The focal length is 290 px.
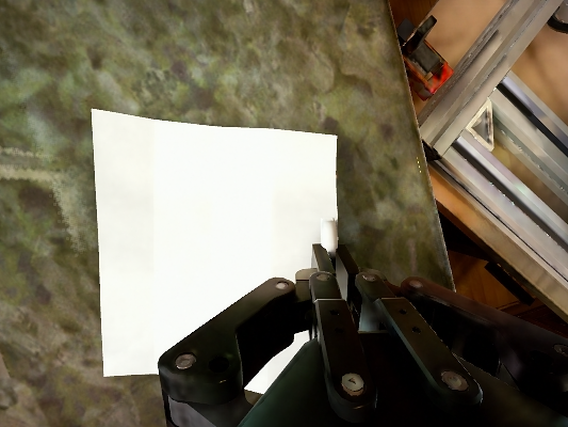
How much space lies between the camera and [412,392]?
0.243ft

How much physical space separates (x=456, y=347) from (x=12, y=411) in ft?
0.885

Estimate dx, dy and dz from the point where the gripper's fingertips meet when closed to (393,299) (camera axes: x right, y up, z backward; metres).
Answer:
(0.014, -0.003, 0.069)

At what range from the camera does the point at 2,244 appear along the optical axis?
18.6 centimetres

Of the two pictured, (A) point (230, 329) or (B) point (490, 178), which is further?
(B) point (490, 178)

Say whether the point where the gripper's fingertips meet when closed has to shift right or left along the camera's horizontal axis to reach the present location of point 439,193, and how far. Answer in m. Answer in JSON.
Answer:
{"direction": "right", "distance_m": 0.156}

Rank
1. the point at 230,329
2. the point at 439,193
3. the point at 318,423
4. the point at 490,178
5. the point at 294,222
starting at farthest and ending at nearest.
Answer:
the point at 439,193 → the point at 490,178 → the point at 294,222 → the point at 230,329 → the point at 318,423

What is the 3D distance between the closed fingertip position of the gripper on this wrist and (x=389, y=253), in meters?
0.063

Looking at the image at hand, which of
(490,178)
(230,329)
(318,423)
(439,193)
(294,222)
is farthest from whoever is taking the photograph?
(439,193)

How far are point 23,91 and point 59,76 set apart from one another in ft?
0.075

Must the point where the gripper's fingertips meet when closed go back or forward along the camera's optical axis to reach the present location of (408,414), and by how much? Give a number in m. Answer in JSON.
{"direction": "back", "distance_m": 0.103}

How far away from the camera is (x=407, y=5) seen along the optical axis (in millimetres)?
1106

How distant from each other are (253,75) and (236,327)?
0.530 ft

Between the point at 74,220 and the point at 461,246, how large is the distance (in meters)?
0.529

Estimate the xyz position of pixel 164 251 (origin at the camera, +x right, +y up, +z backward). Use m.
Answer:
(-0.077, -0.025, -0.189)

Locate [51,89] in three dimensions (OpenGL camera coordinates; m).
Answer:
(-0.144, 0.077, -0.182)

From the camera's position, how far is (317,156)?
16.9 centimetres

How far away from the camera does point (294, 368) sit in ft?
0.269

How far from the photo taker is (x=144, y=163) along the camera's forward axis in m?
0.187

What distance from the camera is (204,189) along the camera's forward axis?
184mm

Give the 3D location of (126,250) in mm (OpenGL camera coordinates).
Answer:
(-102, -24, -189)

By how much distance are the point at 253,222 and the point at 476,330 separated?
0.395 feet

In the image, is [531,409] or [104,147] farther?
[104,147]

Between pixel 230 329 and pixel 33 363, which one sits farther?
pixel 33 363

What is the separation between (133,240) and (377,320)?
158 mm

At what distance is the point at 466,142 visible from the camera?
0.287 meters

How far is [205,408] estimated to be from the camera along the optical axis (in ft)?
0.252
